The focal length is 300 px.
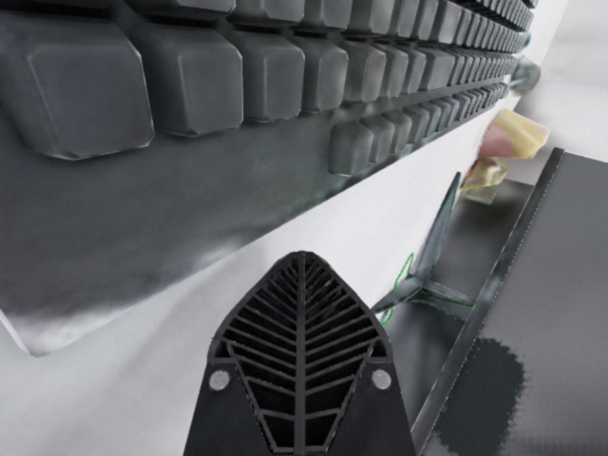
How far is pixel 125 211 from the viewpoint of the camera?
59 mm

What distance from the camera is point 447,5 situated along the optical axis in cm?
12.3

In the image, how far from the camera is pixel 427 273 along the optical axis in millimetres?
489

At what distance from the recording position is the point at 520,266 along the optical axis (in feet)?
1.335

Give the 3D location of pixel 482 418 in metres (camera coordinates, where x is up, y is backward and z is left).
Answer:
(-0.205, -0.319, -0.192)

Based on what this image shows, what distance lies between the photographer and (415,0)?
101 millimetres

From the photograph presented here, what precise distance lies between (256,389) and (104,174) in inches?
2.28

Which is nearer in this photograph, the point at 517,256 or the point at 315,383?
the point at 315,383

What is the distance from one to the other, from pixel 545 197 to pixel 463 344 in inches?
11.21

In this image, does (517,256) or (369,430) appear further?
(517,256)

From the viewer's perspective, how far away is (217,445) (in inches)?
2.39

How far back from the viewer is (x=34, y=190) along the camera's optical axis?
46 mm

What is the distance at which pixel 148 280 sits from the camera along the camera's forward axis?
0.068 meters

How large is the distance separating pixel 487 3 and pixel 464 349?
344mm

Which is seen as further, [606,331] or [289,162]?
[606,331]

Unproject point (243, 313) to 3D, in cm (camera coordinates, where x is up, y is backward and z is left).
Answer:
(-2.6, -8.9, 1.8)

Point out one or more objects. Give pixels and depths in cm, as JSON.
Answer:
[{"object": "packet", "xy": [484, 166], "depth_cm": 57.0}]

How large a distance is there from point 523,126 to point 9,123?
71.7cm
